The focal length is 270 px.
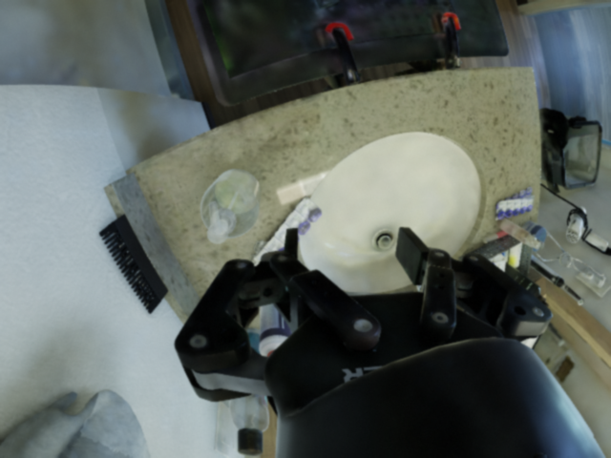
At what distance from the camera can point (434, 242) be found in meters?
0.62

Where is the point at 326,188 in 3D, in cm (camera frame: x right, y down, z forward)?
(4.6, -8.6, 55.7)

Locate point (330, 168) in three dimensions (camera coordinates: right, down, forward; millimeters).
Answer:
(42, -100, 429)

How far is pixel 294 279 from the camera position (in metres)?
0.10

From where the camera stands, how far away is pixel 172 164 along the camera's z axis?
0.39 meters

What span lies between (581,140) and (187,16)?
203.9cm

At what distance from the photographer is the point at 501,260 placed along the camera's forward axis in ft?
1.81

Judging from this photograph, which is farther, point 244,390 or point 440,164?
point 440,164

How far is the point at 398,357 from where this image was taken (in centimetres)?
6.8

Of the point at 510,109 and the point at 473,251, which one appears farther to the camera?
the point at 473,251

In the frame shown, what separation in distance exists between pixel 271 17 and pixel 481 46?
1.333 feet

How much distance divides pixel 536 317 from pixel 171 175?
46.9 centimetres

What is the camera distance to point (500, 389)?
0.03m

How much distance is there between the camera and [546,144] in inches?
30.00

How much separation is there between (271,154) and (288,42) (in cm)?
18.2

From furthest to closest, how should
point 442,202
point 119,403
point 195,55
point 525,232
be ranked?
point 195,55
point 442,202
point 525,232
point 119,403

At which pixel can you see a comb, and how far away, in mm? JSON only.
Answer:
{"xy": [143, 262], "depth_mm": 355}

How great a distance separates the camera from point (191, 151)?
1.273ft
